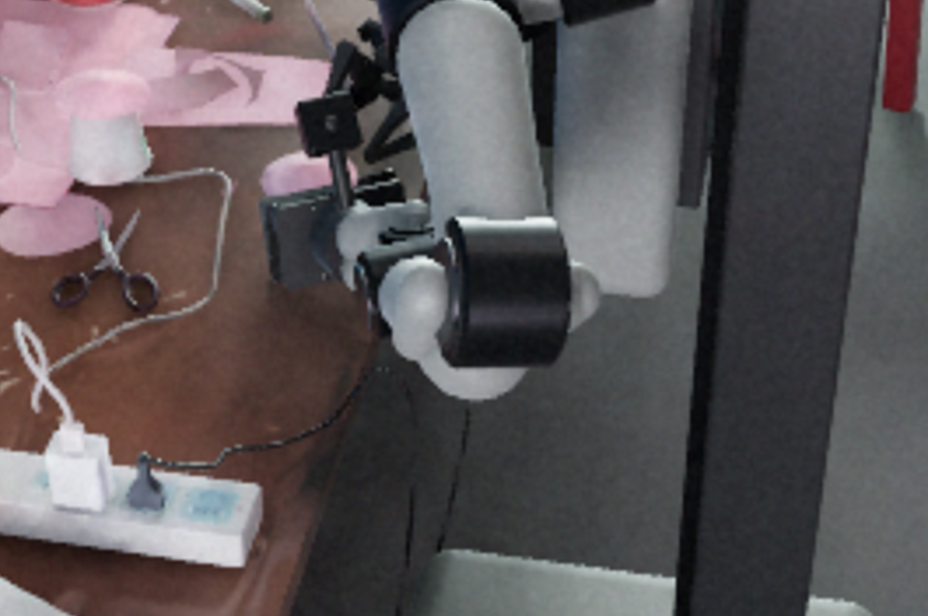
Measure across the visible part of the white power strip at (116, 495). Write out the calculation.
Physical size ~ 6.0 cm
Edge pixels: (109, 549), (121, 465)
Size in the image = sqrt((121 - 109)**2 + (549 - 465)**2) = 85 px
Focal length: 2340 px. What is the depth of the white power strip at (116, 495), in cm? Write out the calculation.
Depth = focal length * physical size / size in the image = 2340 * 6.0 / 85 = 165.2 cm
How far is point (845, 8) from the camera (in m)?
1.632
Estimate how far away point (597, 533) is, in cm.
267.5
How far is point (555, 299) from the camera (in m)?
1.317
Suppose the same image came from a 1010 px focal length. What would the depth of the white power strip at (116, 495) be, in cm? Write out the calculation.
Depth = focal length * physical size / size in the image = 1010 * 6.0 / 85 = 71.3 cm
